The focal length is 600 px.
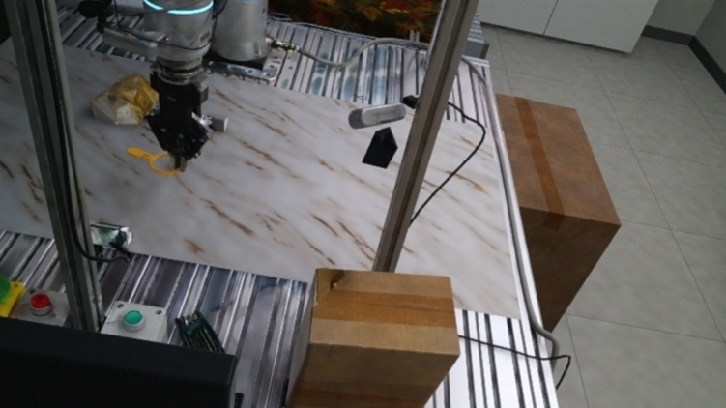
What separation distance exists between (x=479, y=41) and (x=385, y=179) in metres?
1.083

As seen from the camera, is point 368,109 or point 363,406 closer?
point 368,109

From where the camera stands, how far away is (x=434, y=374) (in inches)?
29.82

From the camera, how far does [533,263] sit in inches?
70.91

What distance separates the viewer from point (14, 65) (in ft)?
4.375

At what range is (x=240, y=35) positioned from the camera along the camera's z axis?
1.443 metres

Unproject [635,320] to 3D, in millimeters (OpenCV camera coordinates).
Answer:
(985, 421, 2161)

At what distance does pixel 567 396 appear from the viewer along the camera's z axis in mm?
1858

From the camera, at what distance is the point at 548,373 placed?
0.974 m

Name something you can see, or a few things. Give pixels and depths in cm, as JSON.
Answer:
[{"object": "yellow bubble ring", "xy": [137, 152], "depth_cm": 110.6}, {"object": "brown box", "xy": [338, 357], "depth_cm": 72.2}]

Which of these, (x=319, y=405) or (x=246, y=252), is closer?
(x=319, y=405)

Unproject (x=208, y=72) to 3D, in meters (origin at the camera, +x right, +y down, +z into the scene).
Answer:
(-0.379, -0.321, 1.461)

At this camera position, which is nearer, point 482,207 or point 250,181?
point 250,181

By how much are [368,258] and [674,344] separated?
154.0cm

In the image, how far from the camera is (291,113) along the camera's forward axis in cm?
139.5

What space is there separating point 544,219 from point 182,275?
1.069 m

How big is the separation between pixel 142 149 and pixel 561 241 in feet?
3.842

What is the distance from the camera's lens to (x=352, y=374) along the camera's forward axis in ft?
2.485
